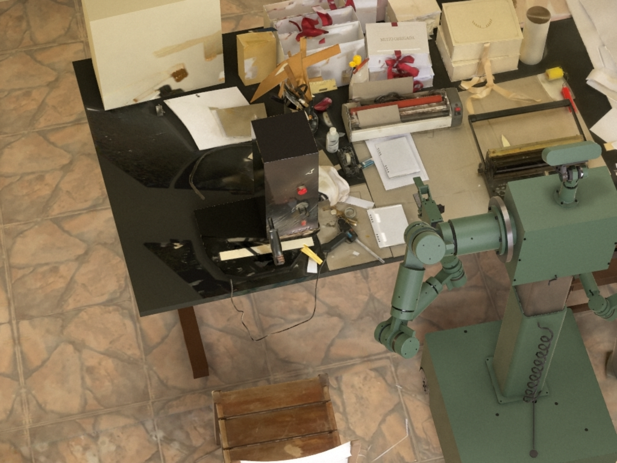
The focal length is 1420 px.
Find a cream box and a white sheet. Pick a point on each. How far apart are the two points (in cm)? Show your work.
Cream box: pixel (473, 25), depth ~ 493.4 cm
White sheet: pixel (216, 128), depth ~ 486.1 cm
Difference in the image plane ~ 96.2 cm
Depth difference = 493.4 - 486.1 = 7.3 cm
Straight-line distance = sqrt(difference in the image plane**2 + depth difference**2) = sqrt(96.2**2 + 7.3**2) = 96.5 cm
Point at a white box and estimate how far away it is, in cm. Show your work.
Location: (412, 44)
Opposite edges: (365, 51), (428, 49)
Size in pixels = sqrt((428 - 365)**2 + (51 - 49)**2) = 63 px
Physical size ~ 21.5 cm
Depth = focal length * physical size / size in pixels = 1420 * 21.5 / 63 = 484.6 cm
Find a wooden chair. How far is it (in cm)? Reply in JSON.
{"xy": [253, 403], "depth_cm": 470.2}
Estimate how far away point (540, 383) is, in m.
4.81
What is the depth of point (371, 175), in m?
4.78
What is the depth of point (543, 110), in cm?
494.1
